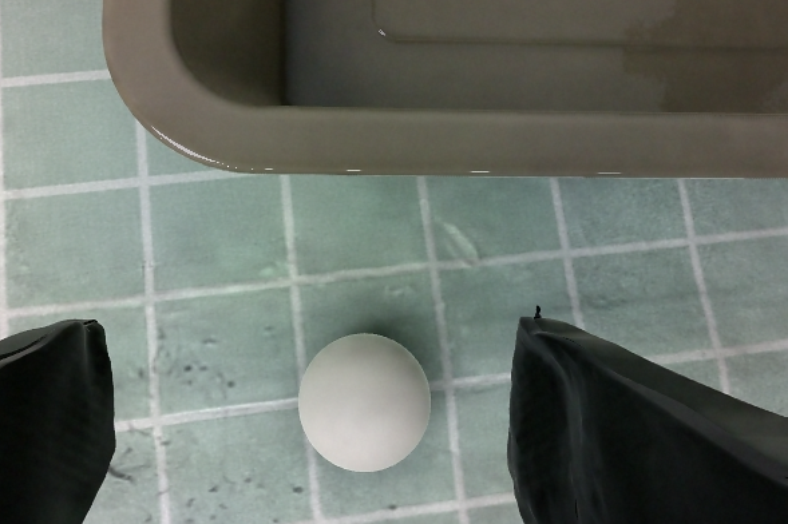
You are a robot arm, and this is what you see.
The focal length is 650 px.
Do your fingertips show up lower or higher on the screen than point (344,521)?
The fingertips are higher in the picture.
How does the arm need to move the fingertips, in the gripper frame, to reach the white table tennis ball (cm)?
0.6 cm to the right, 5.1 cm down and 7.8 cm forward from the fingertips.
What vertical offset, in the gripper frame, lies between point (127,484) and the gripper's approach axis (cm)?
You need 8.8 cm down.
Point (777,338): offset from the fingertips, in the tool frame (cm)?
Measured from the fingertips in the gripper frame, point (777,338) lies 15.2 cm to the right, 5.1 cm down and 12.9 cm forward.
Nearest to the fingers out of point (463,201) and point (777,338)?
That would be point (463,201).
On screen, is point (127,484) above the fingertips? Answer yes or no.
No.
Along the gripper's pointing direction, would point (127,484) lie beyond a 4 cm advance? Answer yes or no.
Yes.
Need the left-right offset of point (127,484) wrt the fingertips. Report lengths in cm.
Approximately 6.9 cm to the left.
